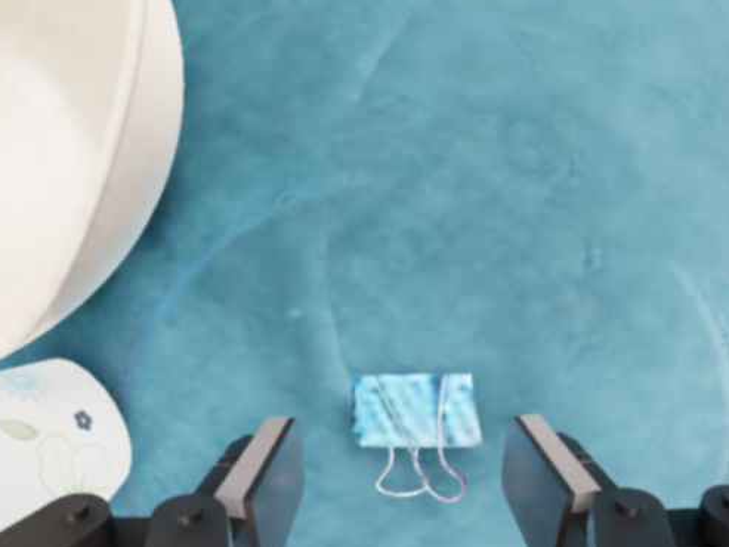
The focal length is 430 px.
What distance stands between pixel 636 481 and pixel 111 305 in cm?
18.3

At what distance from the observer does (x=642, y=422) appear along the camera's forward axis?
112 mm

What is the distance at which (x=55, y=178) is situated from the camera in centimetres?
11.2

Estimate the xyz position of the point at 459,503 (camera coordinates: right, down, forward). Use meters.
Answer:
(0.029, 0.072, 0.119)

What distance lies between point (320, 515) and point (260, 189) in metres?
0.101

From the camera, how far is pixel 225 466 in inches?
3.08

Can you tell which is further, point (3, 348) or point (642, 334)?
point (642, 334)

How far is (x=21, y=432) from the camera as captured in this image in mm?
81

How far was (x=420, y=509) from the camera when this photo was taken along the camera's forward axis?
120 mm

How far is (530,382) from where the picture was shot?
0.371 ft

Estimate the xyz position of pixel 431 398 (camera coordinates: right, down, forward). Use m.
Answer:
(0.017, 0.033, 0.111)

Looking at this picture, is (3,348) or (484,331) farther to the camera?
(484,331)

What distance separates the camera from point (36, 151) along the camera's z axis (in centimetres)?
11.1

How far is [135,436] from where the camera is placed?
126 mm

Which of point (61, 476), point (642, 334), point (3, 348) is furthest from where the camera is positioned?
point (642, 334)

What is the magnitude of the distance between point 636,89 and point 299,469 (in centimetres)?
14.0

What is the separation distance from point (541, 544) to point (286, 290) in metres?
0.088
